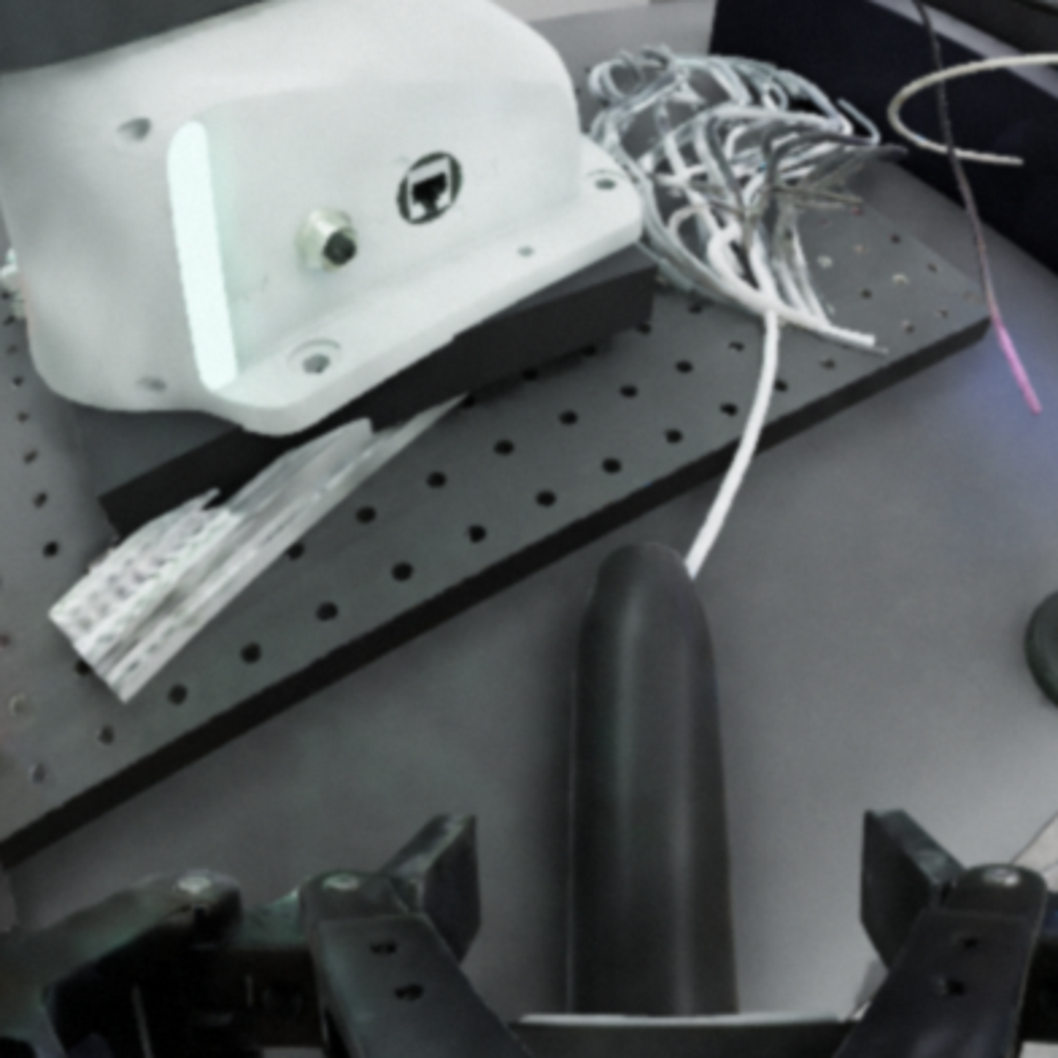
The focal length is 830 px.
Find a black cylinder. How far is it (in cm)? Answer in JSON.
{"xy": [641, 886], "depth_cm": 17.3}
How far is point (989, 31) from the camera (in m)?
0.383
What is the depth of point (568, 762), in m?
0.228
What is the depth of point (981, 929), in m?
0.069
